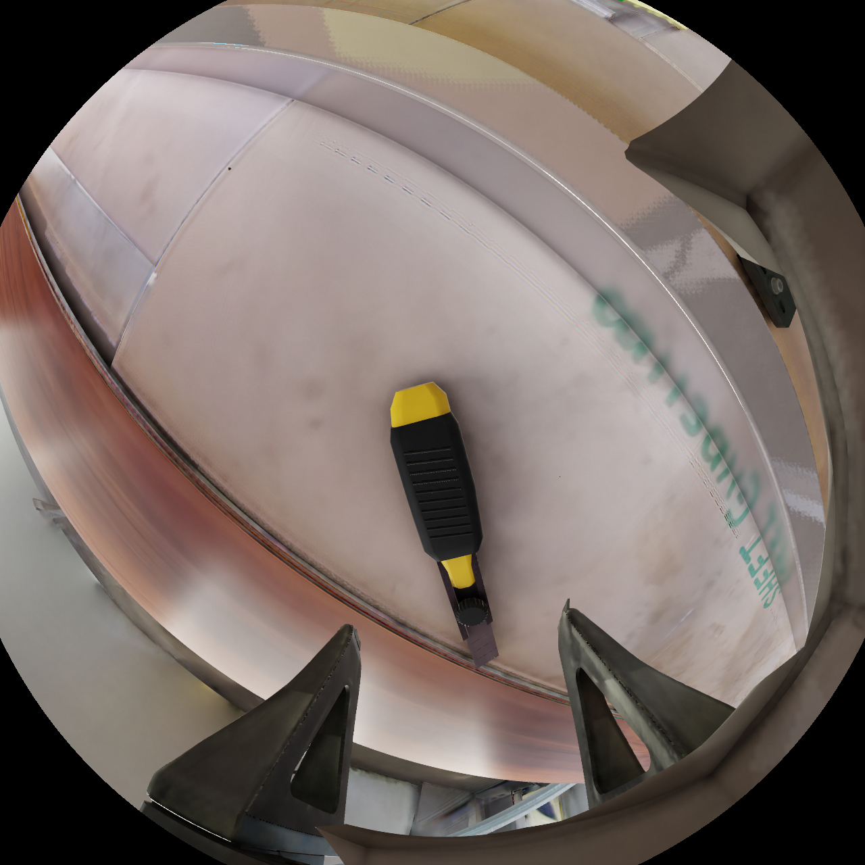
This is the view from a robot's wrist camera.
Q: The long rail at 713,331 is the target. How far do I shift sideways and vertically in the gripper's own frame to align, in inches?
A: 4.7 inches right / 3.8 inches up
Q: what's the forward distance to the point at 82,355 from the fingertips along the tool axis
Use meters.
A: 0.087 meters
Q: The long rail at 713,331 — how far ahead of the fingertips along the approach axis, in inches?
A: 2.1 inches
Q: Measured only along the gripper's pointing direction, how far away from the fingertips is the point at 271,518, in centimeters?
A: 8.6 centimeters
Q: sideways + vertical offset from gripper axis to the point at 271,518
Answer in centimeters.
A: 10.7 centimeters left / 1.8 centimeters down
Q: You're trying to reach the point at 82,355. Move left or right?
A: left
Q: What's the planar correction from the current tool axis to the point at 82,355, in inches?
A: 11.0 inches left / 3.9 inches up
